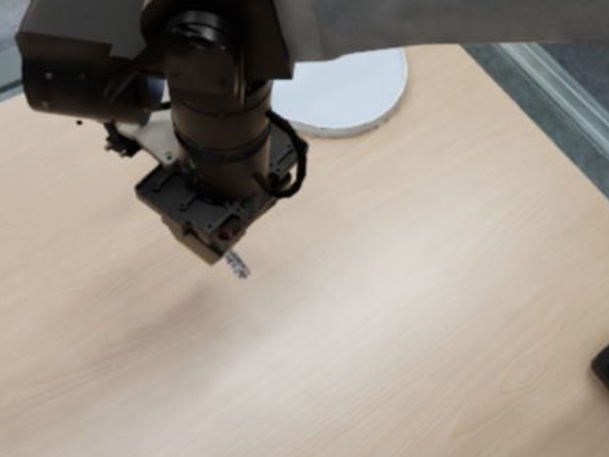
Depth check: which is nearer the camera, the spot at pixel 325,177 or the spot at pixel 299,408?
Measured from the camera, the closer of the spot at pixel 325,177 and the spot at pixel 299,408 is the spot at pixel 299,408.
Depth check: which is nearer the camera, the spot at pixel 2,400 or the spot at pixel 126,95?
Measured from the camera, the closer of the spot at pixel 2,400 and the spot at pixel 126,95 is the spot at pixel 126,95.
Depth check: which is nearer the camera, the spot at pixel 519,59 or the spot at pixel 423,265?
Measured from the camera, the closer of the spot at pixel 519,59 and the spot at pixel 423,265 is the spot at pixel 423,265.
